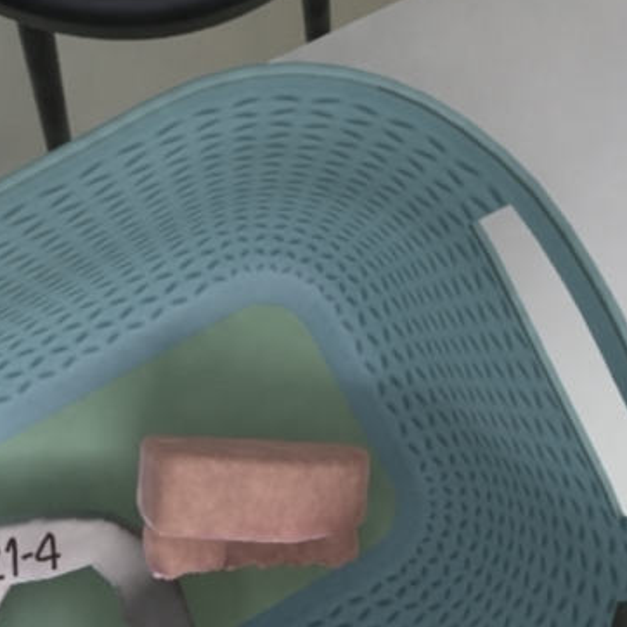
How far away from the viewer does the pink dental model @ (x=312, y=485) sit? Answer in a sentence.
In camera coordinates, the pink dental model @ (x=312, y=485) has a depth of 15.5 centimeters.
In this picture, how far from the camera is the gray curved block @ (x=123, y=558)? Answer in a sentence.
The image puts the gray curved block @ (x=123, y=558) at a depth of 16.6 centimeters.
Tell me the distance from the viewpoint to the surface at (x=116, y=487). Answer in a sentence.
The z-distance from the camera to the surface at (x=116, y=487) is 18.3 centimeters.
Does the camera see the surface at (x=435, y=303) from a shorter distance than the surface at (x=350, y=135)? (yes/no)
no
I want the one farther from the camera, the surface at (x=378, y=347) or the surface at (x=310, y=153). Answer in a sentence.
Between the surface at (x=378, y=347) and the surface at (x=310, y=153), the greater distance from the camera belongs to the surface at (x=378, y=347).
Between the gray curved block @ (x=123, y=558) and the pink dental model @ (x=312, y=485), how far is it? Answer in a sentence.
The segment joining the pink dental model @ (x=312, y=485) and the gray curved block @ (x=123, y=558) has a length of 4.6 centimeters.
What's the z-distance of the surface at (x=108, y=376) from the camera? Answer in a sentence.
The camera sees the surface at (x=108, y=376) at a depth of 18.2 centimeters.
